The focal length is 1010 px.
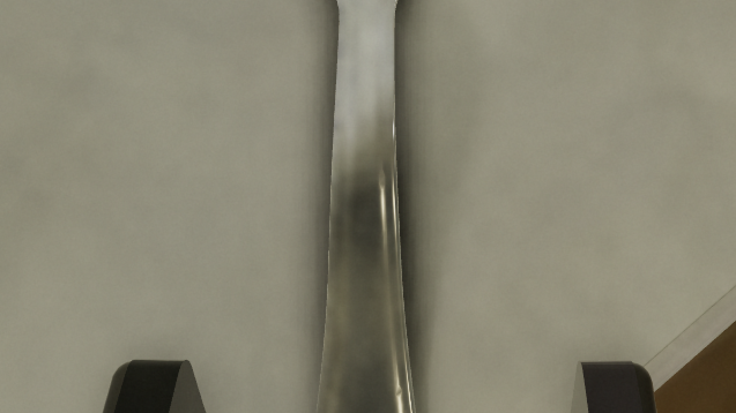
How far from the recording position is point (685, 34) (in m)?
0.15

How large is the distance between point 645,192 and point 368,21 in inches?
1.94

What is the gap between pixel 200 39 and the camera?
15.5 cm

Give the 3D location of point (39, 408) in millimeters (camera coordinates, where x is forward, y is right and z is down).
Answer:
(162, -51, 31)

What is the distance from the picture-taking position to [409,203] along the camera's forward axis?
0.15 m

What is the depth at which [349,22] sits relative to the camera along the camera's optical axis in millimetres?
146

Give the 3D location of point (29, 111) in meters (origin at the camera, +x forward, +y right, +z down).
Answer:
(0.158, -0.051, -0.015)

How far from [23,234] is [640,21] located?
0.10m

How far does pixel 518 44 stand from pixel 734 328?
2.217 feet

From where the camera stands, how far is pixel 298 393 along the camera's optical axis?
0.16 metres

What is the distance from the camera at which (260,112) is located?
15.5 centimetres

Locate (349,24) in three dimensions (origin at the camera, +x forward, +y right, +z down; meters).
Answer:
(0.146, -0.003, -0.026)

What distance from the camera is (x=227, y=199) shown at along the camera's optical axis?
0.16m

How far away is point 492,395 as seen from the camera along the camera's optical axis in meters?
0.16

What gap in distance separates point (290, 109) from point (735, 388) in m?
0.70

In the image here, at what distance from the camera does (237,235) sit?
6.19 inches
